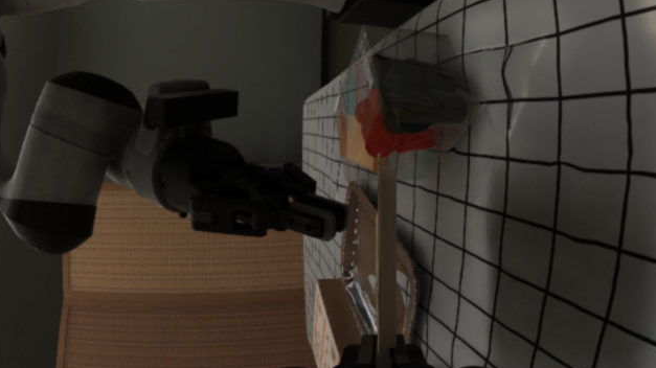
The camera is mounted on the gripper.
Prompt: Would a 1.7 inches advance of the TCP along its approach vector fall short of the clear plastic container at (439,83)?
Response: yep

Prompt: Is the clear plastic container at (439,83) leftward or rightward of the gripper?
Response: right

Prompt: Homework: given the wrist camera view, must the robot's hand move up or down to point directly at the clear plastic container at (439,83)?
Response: up

